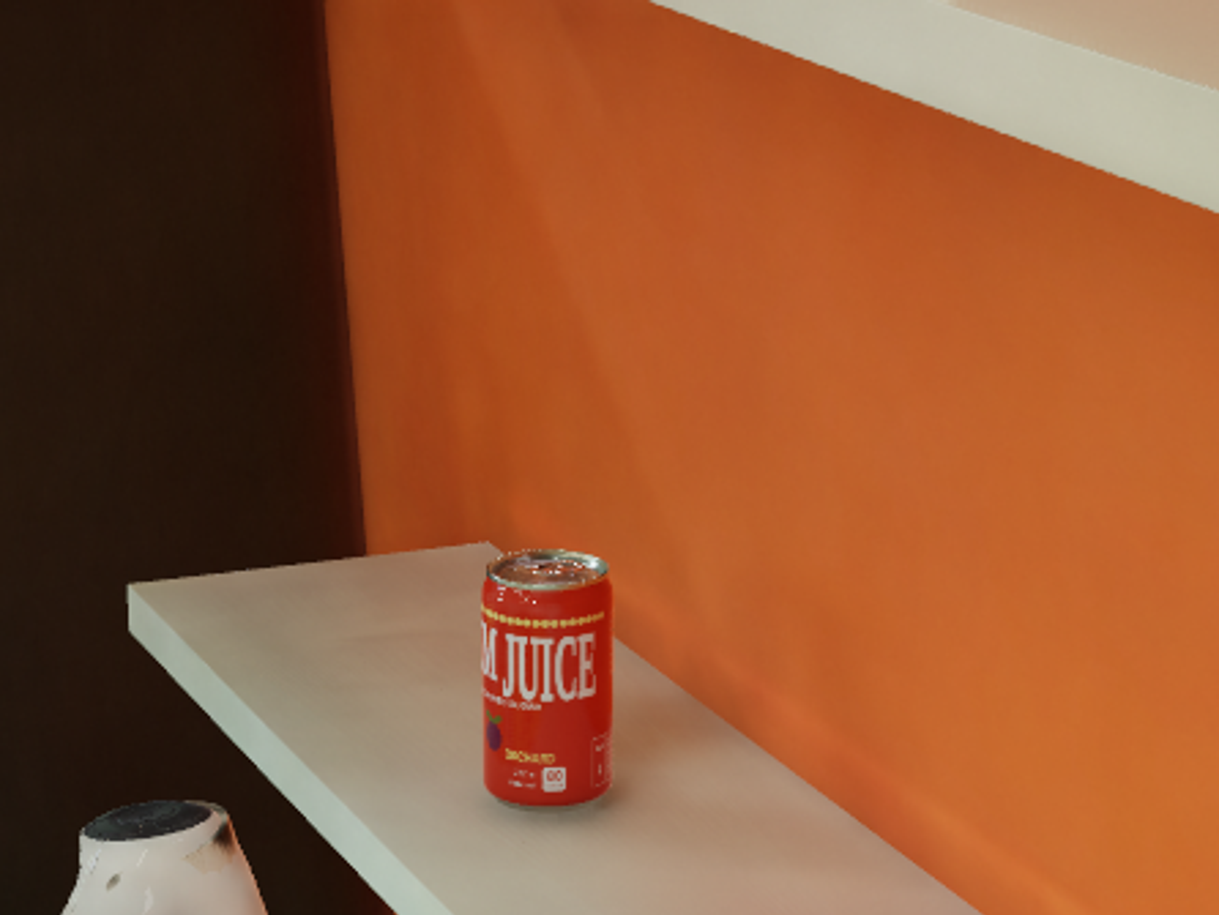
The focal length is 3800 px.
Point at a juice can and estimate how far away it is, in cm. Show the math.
Position in the image: (569, 749)
Endpoints: (548, 549), (548, 813)
Apparent size = 813 − 549 = 264 px
Physical size ≈ 11.6 cm
Depth = focal length × physical size ÷ apparent size = 3800 × 11.6 ÷ 264 = 167.0 cm
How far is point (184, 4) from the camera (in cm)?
209.7
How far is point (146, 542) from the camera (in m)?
2.199
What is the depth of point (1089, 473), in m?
1.383
